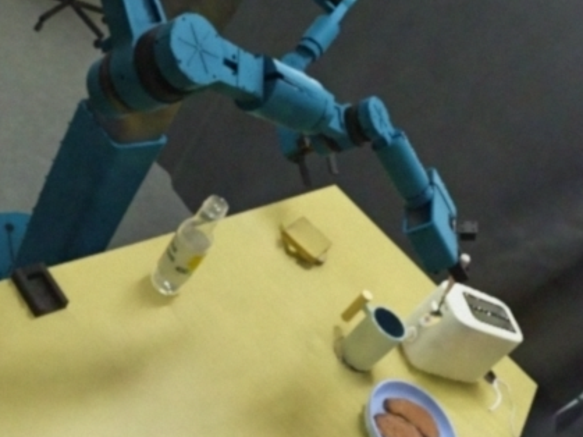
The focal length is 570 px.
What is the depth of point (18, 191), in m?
1.849
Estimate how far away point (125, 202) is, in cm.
113.8
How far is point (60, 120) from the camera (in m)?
2.314
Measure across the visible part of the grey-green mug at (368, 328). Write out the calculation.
Physical span ≈ 12.5 cm
Edges: (342, 355), (388, 309)
Span in the image = √((388 − 342)² + (355 − 309)²) = 65 px
